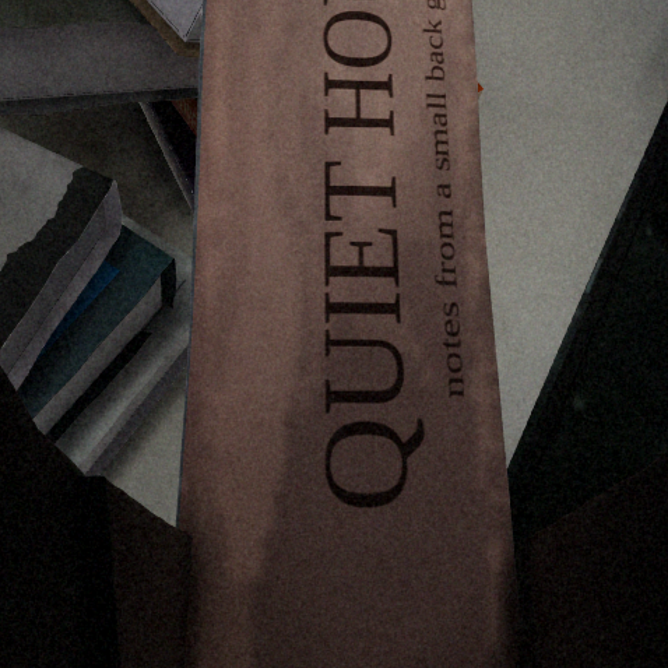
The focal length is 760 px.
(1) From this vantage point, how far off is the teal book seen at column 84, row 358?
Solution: 10.0 inches
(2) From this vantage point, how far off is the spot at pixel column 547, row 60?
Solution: 18.4 inches
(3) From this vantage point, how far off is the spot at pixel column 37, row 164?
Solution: 9.6 inches
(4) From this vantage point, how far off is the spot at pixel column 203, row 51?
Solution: 4.2 inches
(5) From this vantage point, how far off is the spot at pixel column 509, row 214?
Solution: 16.1 inches
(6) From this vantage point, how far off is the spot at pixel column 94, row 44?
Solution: 10.2 inches
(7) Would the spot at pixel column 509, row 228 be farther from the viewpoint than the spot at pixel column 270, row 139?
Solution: yes
